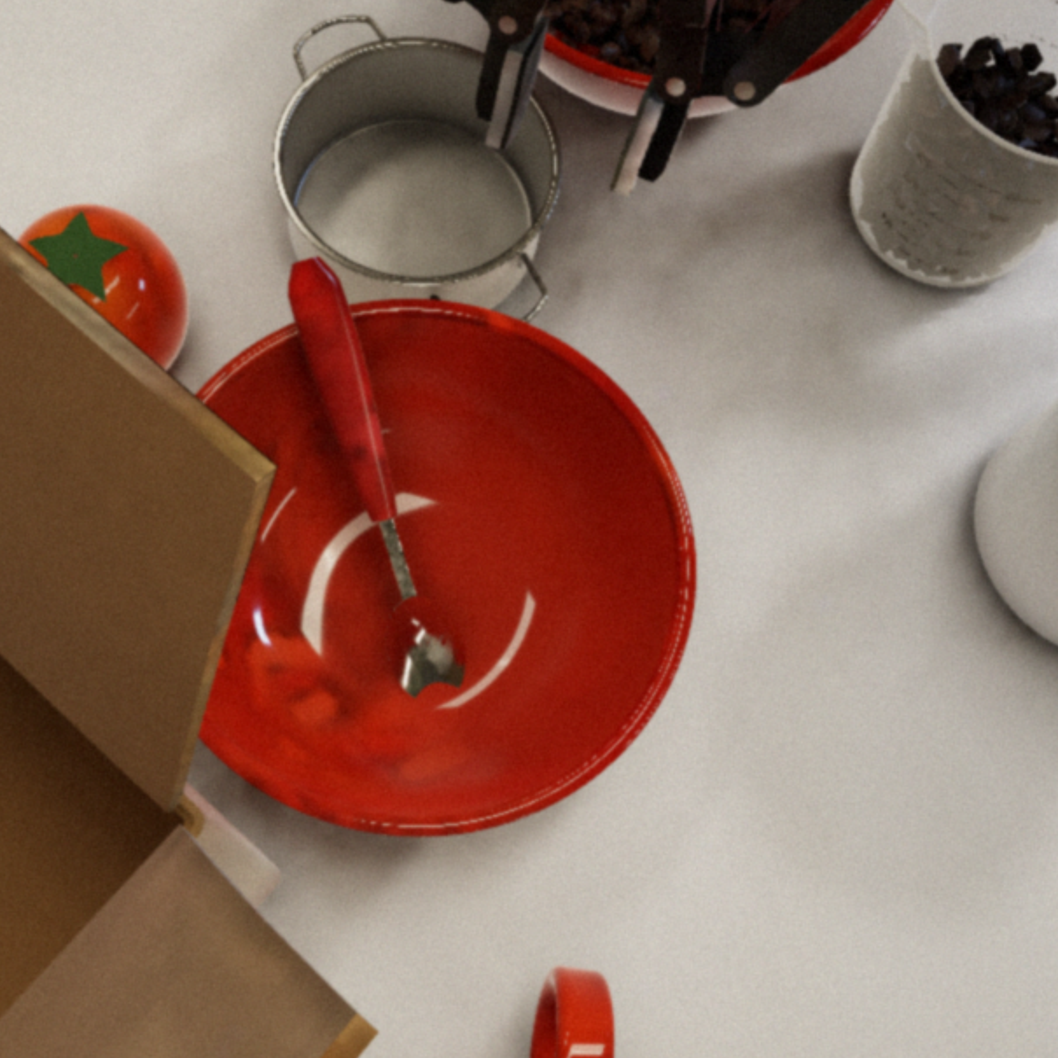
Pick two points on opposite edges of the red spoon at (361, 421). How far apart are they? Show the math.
Actual span ~ 13.6 cm
Endpoints: (316, 257), (435, 683)
Span in the image = sqrt((435 - 316)**2 + (683 - 257)**2) = 442 px
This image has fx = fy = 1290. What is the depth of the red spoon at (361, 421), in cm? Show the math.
Depth = focal length * actual span / span in the image = 1290 * 13.6 / 442 = 39.7 cm
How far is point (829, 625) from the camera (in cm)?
42.5
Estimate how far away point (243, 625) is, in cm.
40.1
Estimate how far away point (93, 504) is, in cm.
17.2
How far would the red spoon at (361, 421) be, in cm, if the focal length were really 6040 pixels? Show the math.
Depth = focal length * actual span / span in the image = 6040 * 13.6 / 442 = 185.8 cm
